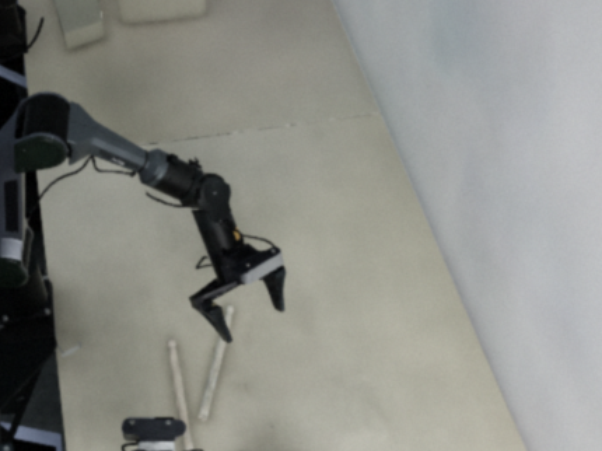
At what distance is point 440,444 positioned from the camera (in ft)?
4.82

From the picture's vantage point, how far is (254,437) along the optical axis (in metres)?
1.47

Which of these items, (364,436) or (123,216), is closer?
(364,436)

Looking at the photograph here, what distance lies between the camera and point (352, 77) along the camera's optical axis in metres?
2.06

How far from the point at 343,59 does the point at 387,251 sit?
0.56m

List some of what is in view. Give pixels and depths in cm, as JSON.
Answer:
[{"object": "wooden drumstick", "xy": [213, 377], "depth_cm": 152.1}]

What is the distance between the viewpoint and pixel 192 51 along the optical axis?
6.892 feet

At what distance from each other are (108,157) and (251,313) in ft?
1.41

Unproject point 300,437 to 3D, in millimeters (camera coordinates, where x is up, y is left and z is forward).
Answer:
(-333, 1, 1470)

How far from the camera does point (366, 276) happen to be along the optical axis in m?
1.69

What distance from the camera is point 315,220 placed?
5.830ft

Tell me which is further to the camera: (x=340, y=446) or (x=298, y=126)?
(x=298, y=126)

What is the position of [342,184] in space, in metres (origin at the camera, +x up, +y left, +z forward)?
(0.081, -0.081, 1.843)

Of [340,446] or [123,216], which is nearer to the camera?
[340,446]

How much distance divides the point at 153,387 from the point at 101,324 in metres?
0.16

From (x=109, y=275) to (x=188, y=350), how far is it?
0.22 m

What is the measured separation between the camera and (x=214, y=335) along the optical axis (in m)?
1.59

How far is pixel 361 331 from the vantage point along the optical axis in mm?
1610
